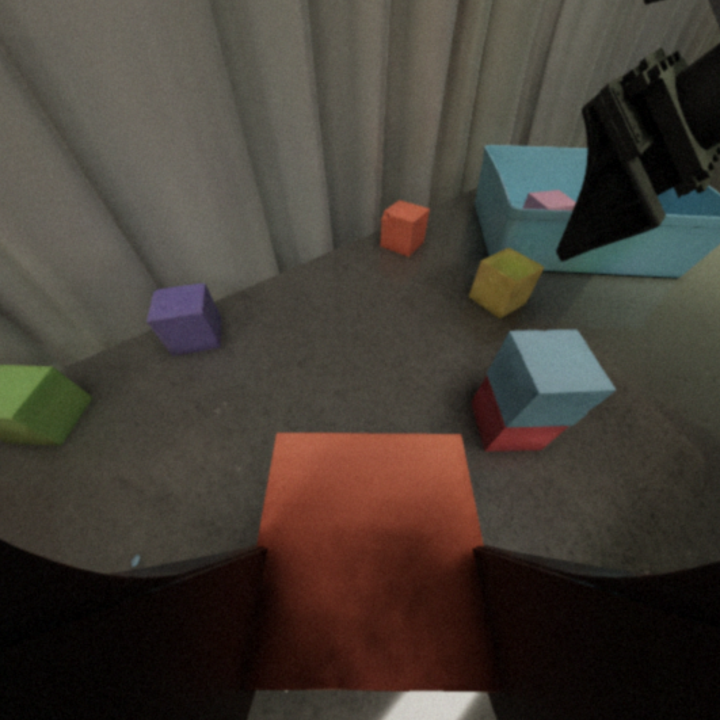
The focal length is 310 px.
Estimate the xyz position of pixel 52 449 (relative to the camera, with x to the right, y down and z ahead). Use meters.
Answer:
(-0.322, 0.096, 0.321)

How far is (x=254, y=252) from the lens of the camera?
1.535 feet

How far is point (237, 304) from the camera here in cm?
46.7

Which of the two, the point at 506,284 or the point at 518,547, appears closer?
the point at 518,547

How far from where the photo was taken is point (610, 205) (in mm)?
254

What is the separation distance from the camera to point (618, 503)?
28.5cm

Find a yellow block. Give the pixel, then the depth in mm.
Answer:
[496,285], 425 mm

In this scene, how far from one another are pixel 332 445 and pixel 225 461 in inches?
10.33

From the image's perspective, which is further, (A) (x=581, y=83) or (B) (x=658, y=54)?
(A) (x=581, y=83)

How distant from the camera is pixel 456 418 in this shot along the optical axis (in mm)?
344

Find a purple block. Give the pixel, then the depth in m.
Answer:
[181,308], 0.370 m

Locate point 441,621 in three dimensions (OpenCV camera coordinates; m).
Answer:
(0.019, 0.063, 0.070)

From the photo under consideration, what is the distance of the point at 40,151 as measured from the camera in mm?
282

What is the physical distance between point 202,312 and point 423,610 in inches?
14.75

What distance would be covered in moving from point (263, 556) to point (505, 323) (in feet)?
1.45

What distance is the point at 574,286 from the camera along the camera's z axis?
49.3 centimetres

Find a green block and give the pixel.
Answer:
(25, 415)

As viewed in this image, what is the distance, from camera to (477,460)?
313mm

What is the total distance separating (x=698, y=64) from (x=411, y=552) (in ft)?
1.13

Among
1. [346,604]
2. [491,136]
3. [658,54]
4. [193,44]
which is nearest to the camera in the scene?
[346,604]

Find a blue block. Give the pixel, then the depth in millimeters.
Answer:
(570, 381), 231 millimeters
